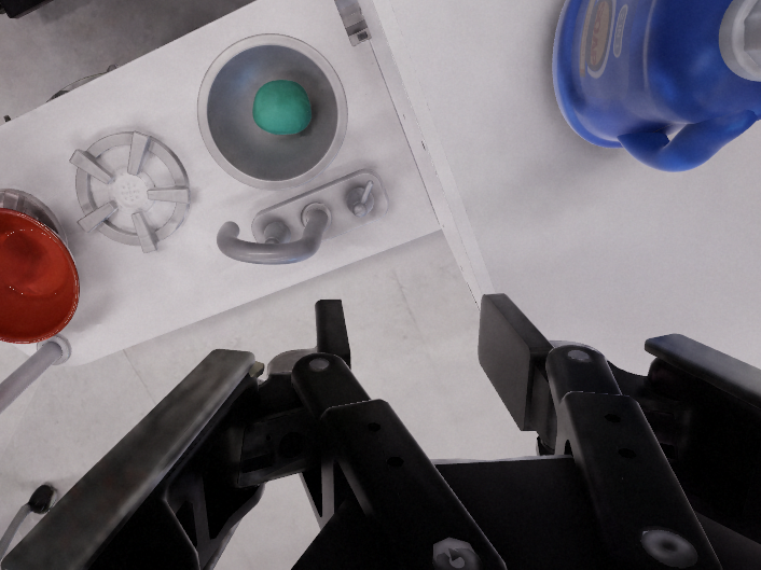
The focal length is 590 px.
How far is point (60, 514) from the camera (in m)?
0.08
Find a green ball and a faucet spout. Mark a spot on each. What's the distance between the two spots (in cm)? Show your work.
Green ball: pixel (289, 115), depth: about 64.2 cm
Faucet spout: pixel (225, 237), depth: about 53.7 cm
Difference across the image: about 14.8 cm
Depth difference = 64.2 - 53.7 = 10.5 cm
Straight-line distance = sqrt(difference across the image^2 + depth difference^2) = sqrt(14.8^2 + 10.5^2) = 18.1 cm
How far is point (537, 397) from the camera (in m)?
0.13
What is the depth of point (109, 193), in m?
0.67
